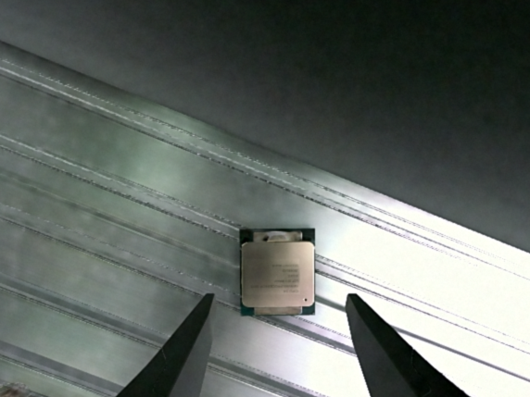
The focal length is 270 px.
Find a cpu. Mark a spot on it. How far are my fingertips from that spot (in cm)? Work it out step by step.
Where the fingertips would meet: at (280, 301), depth ≈ 12.8 cm
Cpu: at (267, 291), depth ≈ 15.6 cm
Forward = object depth − fingertip depth = 15.6 − 12.8 = 2.8 cm
Right of the fingertips ≈ -0.6 cm
Down from the fingertips ≈ 0.5 cm
Distance = √(forward² + right² + down²) = √(2.8² + (-0.6)² + 0.5²) = 2.9 cm
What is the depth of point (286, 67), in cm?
5.5
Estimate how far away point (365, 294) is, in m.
0.163
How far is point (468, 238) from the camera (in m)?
0.162
